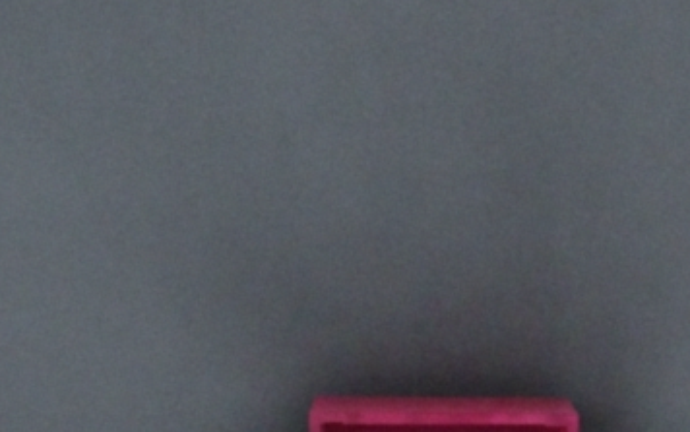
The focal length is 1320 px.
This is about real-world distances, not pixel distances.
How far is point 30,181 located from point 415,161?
4.7 centimetres

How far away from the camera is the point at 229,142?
157 millimetres

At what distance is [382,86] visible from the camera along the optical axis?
154 millimetres

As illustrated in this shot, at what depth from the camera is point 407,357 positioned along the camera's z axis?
0.168 m

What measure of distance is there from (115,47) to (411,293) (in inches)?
1.85

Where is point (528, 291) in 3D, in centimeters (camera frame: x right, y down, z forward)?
(2.3, 0.9, 16.4)

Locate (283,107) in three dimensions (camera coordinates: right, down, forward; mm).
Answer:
(-7, -13, 156)

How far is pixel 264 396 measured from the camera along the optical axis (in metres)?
0.171

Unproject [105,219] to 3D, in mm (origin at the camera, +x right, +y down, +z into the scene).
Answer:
(-29, 0, 162)

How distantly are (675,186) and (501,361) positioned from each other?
0.102 feet

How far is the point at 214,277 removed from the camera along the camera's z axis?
164 millimetres

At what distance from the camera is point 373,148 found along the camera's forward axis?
0.157 meters

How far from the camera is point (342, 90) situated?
15.5 centimetres

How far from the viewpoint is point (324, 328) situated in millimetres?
167

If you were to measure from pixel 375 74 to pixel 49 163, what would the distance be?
0.134 ft

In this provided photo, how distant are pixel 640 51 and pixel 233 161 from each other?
50mm

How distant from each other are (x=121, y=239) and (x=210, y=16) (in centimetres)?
3.1

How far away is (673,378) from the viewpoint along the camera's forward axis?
6.60 inches
